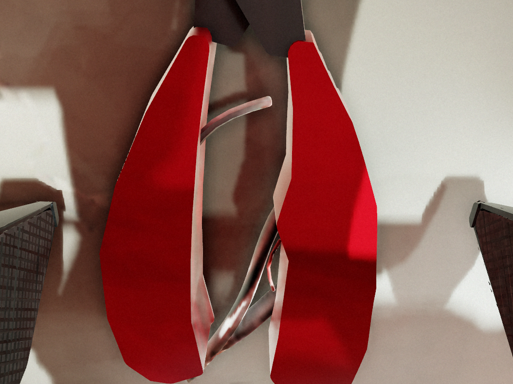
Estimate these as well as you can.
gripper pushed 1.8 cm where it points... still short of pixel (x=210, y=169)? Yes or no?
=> no
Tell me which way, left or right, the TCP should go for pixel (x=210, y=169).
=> left
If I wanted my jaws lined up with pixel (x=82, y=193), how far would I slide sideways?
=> left by 4.0 cm
